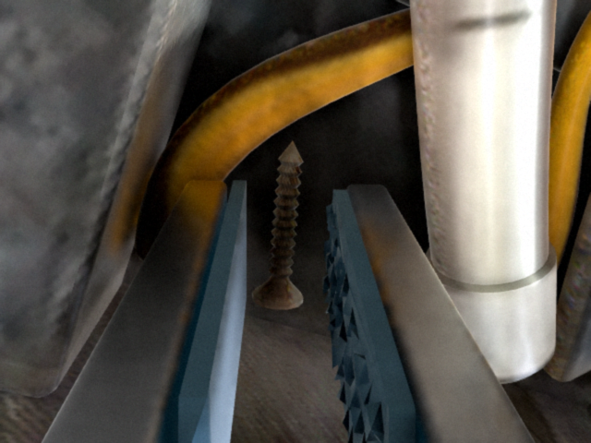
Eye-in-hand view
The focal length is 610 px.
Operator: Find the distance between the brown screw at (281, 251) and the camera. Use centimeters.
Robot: 10.1 centimeters
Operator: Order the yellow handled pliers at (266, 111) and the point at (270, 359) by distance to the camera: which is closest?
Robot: the yellow handled pliers at (266, 111)
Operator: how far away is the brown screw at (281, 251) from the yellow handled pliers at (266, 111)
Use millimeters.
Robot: 24 millimeters
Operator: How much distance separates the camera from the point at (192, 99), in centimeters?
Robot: 10.2 centimeters
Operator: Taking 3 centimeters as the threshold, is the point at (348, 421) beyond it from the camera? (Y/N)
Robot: Y
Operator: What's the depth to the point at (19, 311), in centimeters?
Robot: 7.9 centimeters
